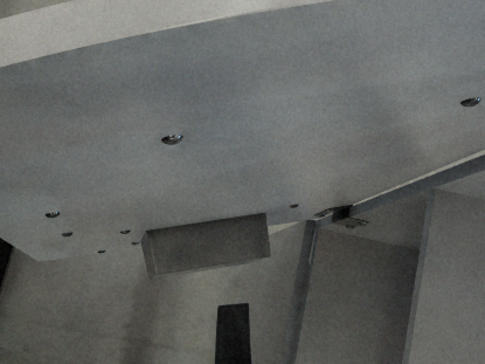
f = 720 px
How far do the fingertips need to slide left or right to match up with the cabinet door at (244,132)? Answer in a sentence.
Answer: The side offset from the fingertips to the cabinet door at (244,132) works out to 3.0 centimeters to the left.
Please say if the point at (424,194) is on the left or right of the tool. Answer in a sentence.
Answer: To line up with the point at (424,194), the gripper must shift right.
Using the camera on the wrist, should the hand be nudged up or down to point right at the cabinet door at (244,132)? Answer in a sentence.
Answer: For the fingers to point right at the cabinet door at (244,132), the wrist-cam view says move up.
